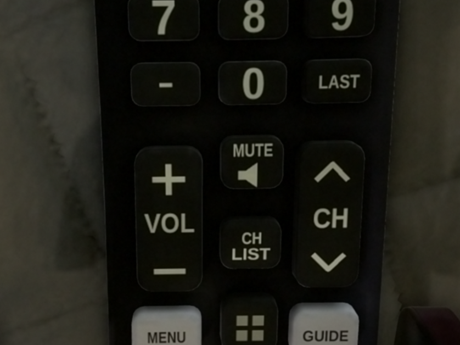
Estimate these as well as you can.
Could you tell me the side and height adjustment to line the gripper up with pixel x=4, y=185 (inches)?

1.4 inches left and 0.8 inches up.

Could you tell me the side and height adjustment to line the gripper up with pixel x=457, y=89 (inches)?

1.9 inches right and 1.5 inches up.

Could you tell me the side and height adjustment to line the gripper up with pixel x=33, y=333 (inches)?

1.3 inches left and 0.5 inches down.

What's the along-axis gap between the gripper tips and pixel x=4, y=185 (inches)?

0.6 inches.

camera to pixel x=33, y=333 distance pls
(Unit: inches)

4.2 inches.

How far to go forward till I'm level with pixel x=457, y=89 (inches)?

0.7 inches.

